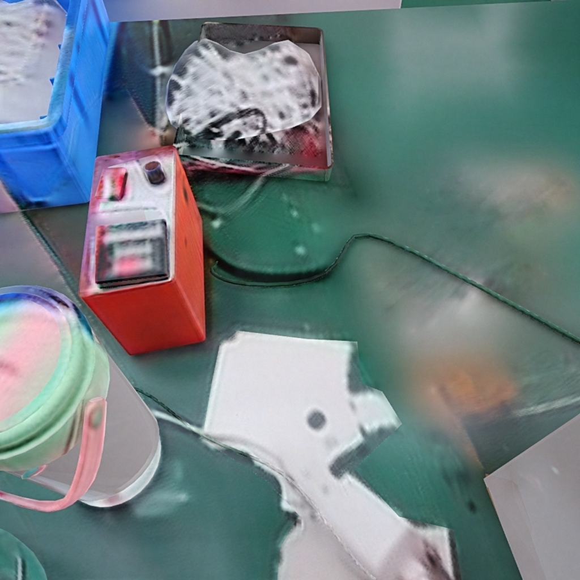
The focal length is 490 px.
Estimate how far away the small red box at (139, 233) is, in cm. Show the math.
Actual size ≈ 17.3 cm
Endpoints: (137, 150), (143, 353)
Apparent size = √((143 − 137)² + (353 − 150)²) = 203 px
Depth = focal length × actual size / apparent size = 490 × 17.3 / 203 = 41.8 cm
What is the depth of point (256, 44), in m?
0.679
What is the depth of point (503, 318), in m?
0.436
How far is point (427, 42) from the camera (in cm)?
67.3
